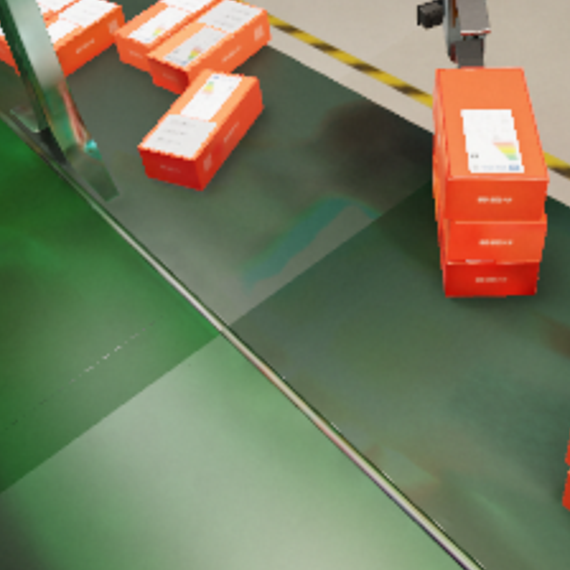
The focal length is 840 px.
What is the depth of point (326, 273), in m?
0.964
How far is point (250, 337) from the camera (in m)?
0.920
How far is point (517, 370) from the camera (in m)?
0.823
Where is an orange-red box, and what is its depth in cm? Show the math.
Position in the image: (225, 120)
Edge pixels: (161, 180), (239, 76)
Span in the image = √((239 - 161)² + (180 - 76)²) = 130 px
True span ≈ 19.0 cm
Depth = focal length · true span / span in the image = 840 · 19.0 / 130 = 122.8 cm
